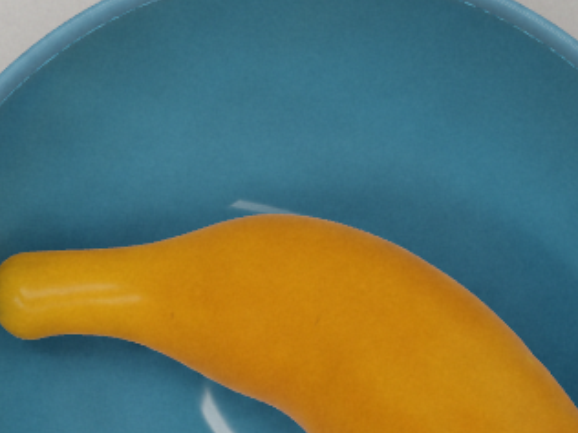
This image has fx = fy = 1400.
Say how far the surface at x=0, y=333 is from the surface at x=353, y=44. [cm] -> Just about 8.6cm.
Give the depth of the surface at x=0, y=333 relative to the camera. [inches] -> Looks like 10.5in.
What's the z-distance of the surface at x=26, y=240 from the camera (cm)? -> About 26.6cm.
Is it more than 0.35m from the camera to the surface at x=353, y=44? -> No
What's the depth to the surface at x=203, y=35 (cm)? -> Estimated at 25.5cm.
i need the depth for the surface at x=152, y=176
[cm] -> Somewhere near 27.8cm.
